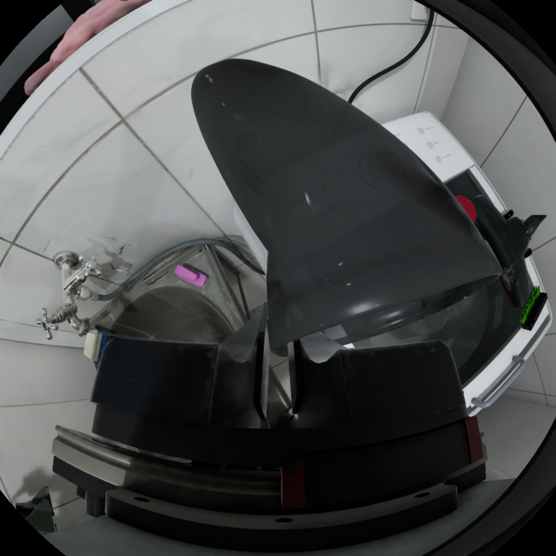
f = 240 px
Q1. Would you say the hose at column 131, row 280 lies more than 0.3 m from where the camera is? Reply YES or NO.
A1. YES.

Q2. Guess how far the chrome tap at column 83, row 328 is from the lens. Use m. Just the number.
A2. 0.338

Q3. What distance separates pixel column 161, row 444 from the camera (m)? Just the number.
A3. 0.023

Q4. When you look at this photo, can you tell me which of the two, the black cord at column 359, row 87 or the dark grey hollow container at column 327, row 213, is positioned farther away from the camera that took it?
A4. black cord

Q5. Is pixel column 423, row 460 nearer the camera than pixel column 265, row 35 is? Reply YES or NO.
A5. YES.

